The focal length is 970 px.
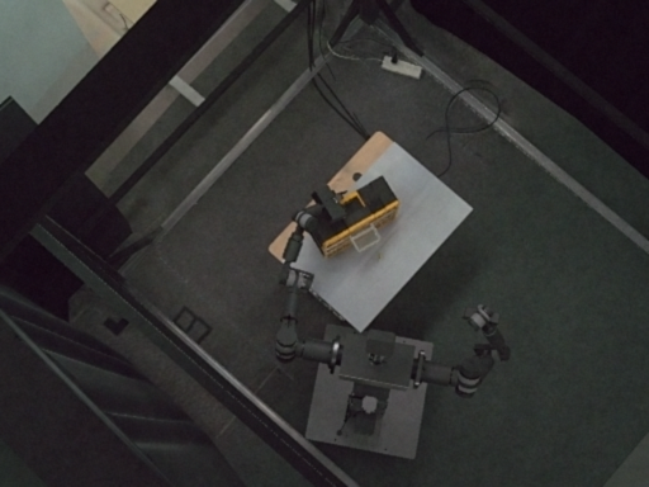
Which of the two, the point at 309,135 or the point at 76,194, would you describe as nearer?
the point at 76,194

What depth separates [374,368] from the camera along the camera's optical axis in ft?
12.888

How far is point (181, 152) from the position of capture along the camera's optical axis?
212.57 inches

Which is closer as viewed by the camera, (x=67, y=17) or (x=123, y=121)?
(x=123, y=121)

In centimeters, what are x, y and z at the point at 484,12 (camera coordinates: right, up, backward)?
(72.1, 104.0, -438.1)

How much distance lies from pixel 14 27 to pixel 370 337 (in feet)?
6.261

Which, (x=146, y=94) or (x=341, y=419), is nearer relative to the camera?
(x=146, y=94)

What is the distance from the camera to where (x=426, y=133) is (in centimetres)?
538.9

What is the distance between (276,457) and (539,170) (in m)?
2.090

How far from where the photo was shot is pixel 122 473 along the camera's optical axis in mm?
5045

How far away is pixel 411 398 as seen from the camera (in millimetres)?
4770

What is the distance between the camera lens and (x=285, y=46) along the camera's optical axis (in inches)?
217.17

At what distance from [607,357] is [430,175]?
1.409 metres

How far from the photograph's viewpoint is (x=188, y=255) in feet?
17.314

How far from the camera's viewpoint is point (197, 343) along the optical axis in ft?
16.983

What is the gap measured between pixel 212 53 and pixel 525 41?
6.350 ft

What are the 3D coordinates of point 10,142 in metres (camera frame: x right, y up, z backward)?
(-1.126, 0.362, -3.496)
